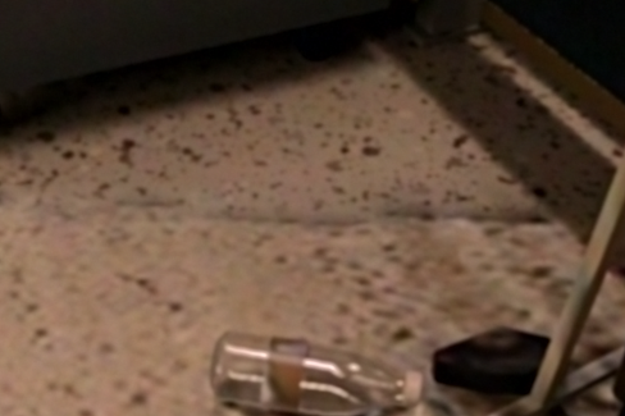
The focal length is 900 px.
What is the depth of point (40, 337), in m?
0.793
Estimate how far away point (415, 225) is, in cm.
91.0
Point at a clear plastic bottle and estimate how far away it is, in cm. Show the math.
Location: (310, 385)
Edges: (210, 363), (419, 393)
Size in pixels = sqrt((419 - 210)^2 + (393 - 363)^2) = 211 px
True size: about 16.7 cm
Distance from the camera = focal length * true size / size in pixels = 900 * 16.7 / 211 = 71.2 cm
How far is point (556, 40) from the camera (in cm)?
105.7
